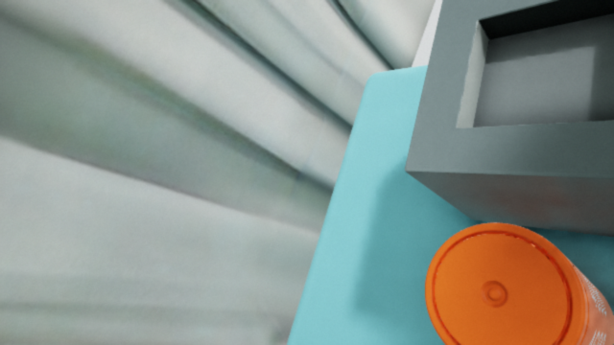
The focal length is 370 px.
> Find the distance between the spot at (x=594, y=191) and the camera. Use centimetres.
Around 12 cm
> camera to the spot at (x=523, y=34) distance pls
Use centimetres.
Around 16 cm
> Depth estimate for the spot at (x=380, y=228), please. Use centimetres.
Around 25 cm
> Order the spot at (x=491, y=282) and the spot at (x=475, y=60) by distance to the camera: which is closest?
The spot at (x=491, y=282)
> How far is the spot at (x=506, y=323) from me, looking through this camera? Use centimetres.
Around 11 cm
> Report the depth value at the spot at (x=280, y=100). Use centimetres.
Around 32 cm
